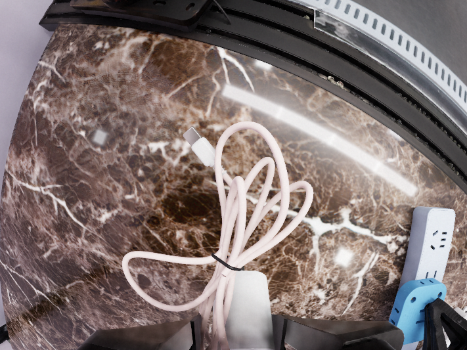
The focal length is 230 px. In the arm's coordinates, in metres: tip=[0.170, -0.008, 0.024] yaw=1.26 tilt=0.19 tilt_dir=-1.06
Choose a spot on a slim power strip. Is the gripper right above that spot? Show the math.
Slim power strip: pixel (433, 236)
Spot straight below the gripper: (240, 301)
Offset right in the picture ≈ 0.177 m
Offset up in the picture ≈ 0.031 m
Picture right, in the arm's axes = (cos(yaw), sin(yaw)) = (cos(1.26), sin(1.26)) = (0.306, 0.952)
Picture up, in the arm's axes = (-sin(yaw), cos(yaw)) = (-0.952, 0.306)
Move = offset right · picture right + offset up · picture up = 0.177 · (0.306, 0.952) + 0.031 · (-0.952, 0.306) = (0.025, 0.178) m
Target = tip + move = (0.170, -0.008) + (0.025, 0.178) = (0.195, 0.170) m
Length of the move = √(0.025² + 0.178²) = 0.180 m
Lined up (within 0.02 m)? 0.180 ≥ 0.02, so no
